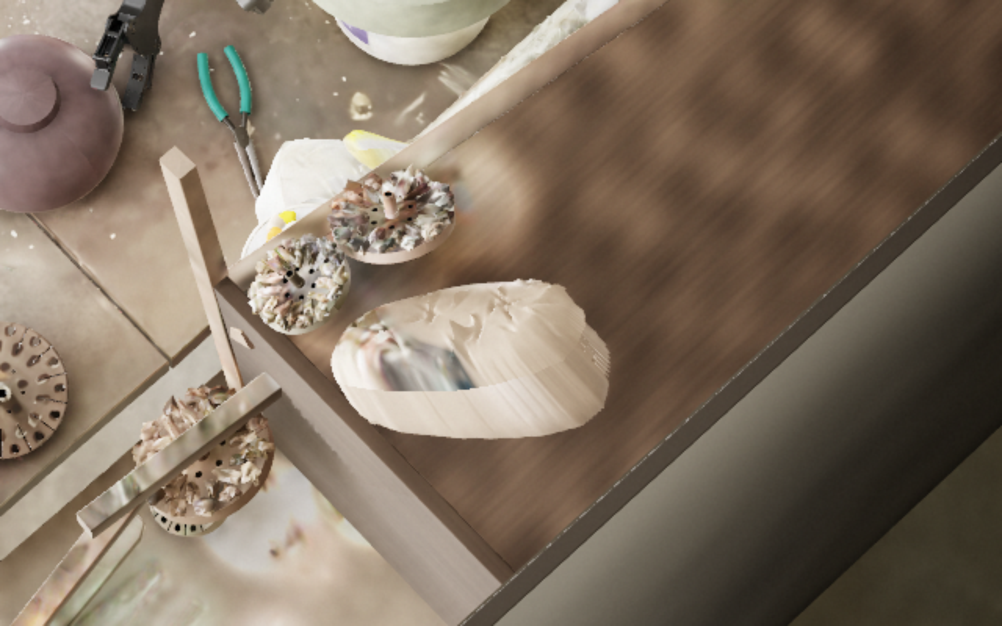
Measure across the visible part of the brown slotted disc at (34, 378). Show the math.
Real size ≈ 11.7 cm
Endpoints: (34, 331), (34, 449)
Size in the image = 449 - 331 = 118 px
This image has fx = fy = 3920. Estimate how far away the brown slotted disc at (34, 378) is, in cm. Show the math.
Distance = focal length · real size / size in the image = 3920 · 11.7 / 118 = 388.7 cm
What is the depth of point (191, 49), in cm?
406.9
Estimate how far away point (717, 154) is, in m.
3.872
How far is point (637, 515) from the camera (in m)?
3.286
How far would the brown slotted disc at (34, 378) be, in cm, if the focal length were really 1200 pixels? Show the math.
Distance = focal length · real size / size in the image = 1200 · 11.7 / 118 = 119.0 cm
